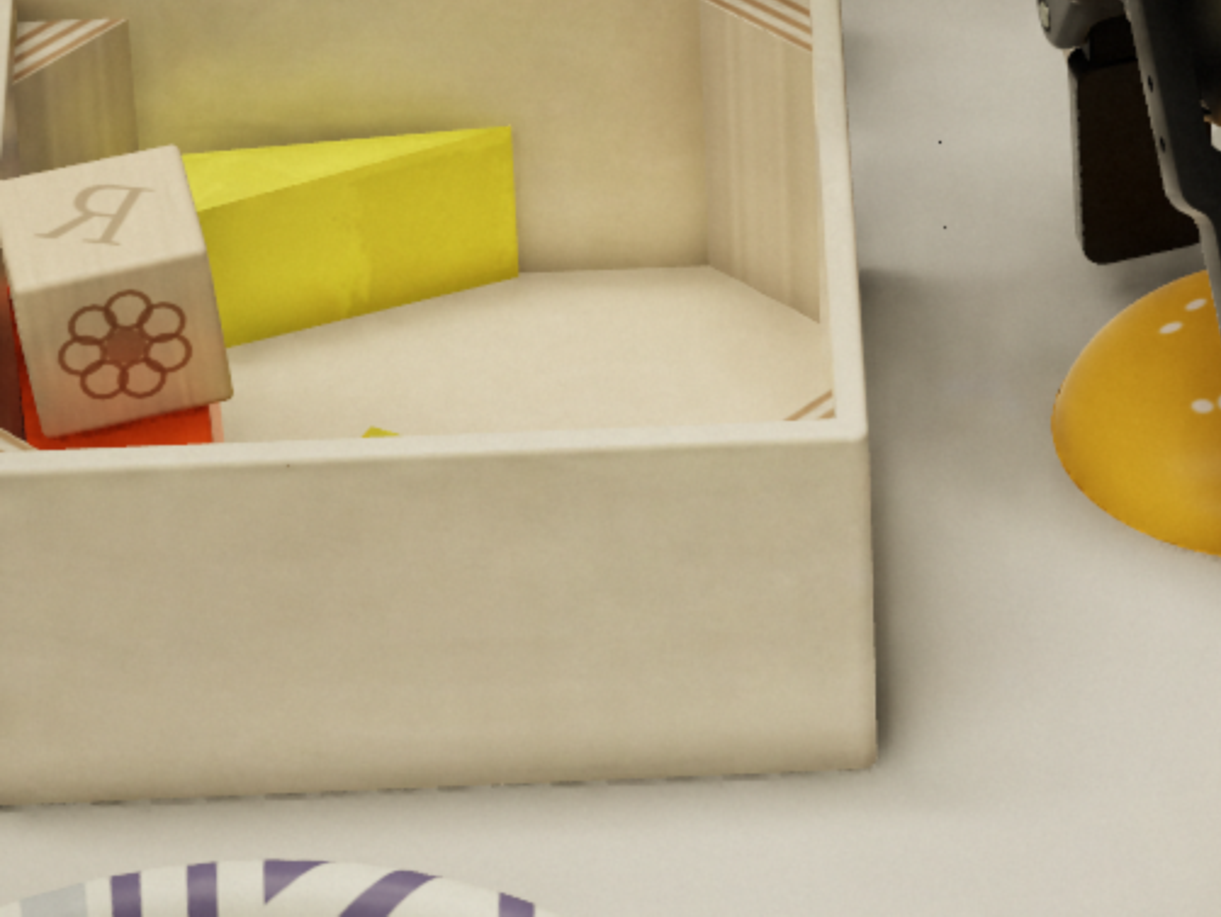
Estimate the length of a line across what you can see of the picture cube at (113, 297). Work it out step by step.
True size ≈ 3.9 cm
Endpoints: (85, 163), (139, 418)
Apparent size = √((139 - 85)² + (418 - 163)²) = 261 px
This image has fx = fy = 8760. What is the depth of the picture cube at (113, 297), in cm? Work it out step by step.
Distance from the camera = focal length · true size / apparent size = 8760 · 3.9 / 261 = 130.9 cm
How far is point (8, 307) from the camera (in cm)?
132.1
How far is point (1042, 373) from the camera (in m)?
1.379
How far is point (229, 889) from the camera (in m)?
1.211
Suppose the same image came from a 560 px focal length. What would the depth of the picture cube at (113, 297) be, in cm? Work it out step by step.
Distance from the camera = focal length · true size / apparent size = 560 · 3.9 / 261 = 8.4 cm
